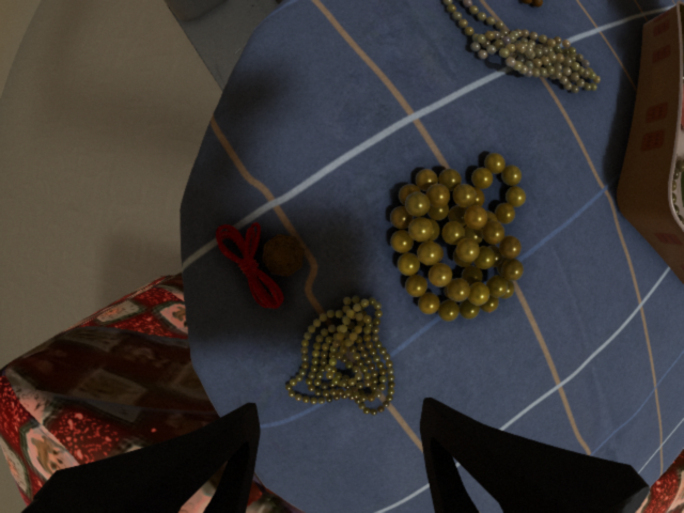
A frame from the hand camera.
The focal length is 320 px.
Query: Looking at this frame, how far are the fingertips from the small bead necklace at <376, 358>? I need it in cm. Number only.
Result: 6.3
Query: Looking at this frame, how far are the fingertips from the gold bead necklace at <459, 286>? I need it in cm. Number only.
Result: 7.8
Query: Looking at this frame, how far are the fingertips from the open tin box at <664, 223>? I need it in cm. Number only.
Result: 21.1
